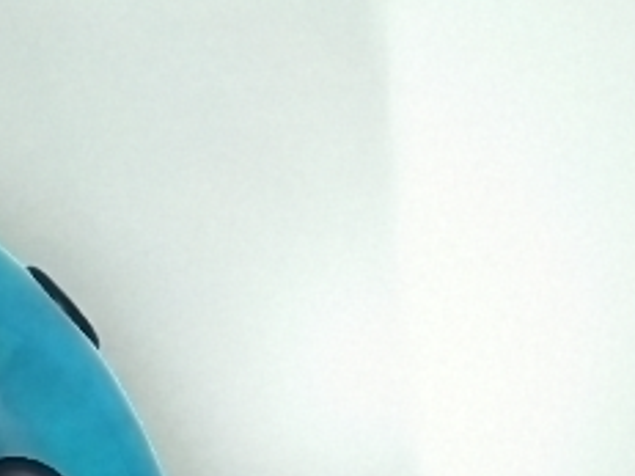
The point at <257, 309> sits twelve centimetres from the camera.
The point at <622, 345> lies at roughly thirteen centimetres from the camera.
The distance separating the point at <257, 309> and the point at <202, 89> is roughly three centimetres.
